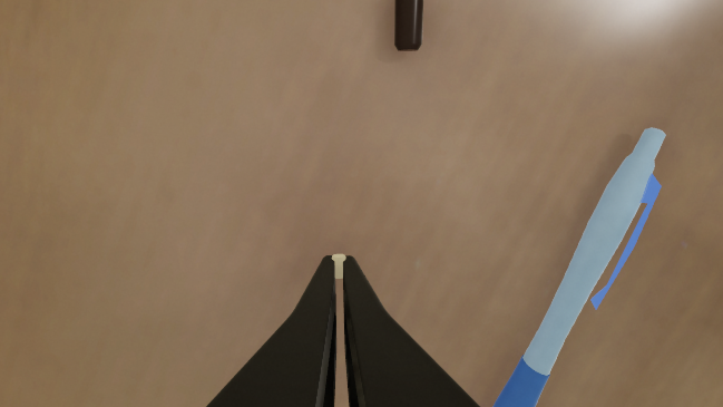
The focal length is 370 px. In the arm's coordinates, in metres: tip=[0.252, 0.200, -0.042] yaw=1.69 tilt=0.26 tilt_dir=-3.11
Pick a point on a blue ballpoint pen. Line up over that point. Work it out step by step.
Blue ballpoint pen: pixel (621, 212)
Going straight down, the gripper lands at: (338, 253)
Error right in the image ≈ 0.087 m
Error up in the image ≈ 0.016 m
Image right, in the arm's axes = (cos(yaw), sin(yaw)) = (cos(1.69), sin(1.69)) = (-0.119, 0.993)
Image up, in the arm's axes = (-sin(yaw), cos(yaw)) = (-0.993, -0.119)
Move = error right × image right + error up × image up = 0.087 × (-0.119, 0.993) + 0.016 × (-0.993, -0.119) = (-0.026, 0.084) m
Goal = tip + move = (0.252, 0.200) + (-0.026, 0.084) = (0.226, 0.284) m
Distance to move = √((-0.026)² + 0.084²) = 0.088 m
Lined up before moving (within 0.02 m)? 0.088 ≥ 0.02, so no
